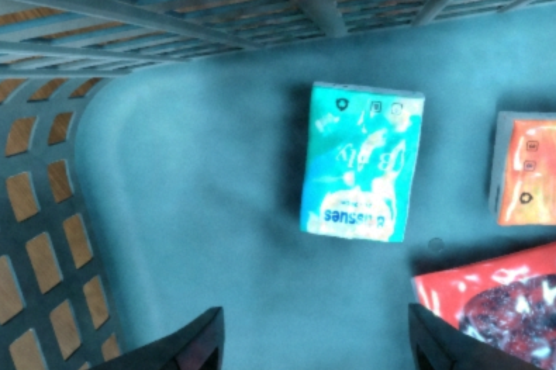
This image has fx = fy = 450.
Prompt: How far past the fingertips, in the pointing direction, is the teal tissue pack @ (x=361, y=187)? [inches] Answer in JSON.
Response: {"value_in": 2.0}

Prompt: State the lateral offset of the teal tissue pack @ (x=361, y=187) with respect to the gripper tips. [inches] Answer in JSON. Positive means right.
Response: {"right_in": 0.8}

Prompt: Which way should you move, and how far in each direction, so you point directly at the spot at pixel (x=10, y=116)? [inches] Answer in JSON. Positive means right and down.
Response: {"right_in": -4.7, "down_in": -2.9}

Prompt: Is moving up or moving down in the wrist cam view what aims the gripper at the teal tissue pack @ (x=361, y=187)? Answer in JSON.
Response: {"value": "up"}

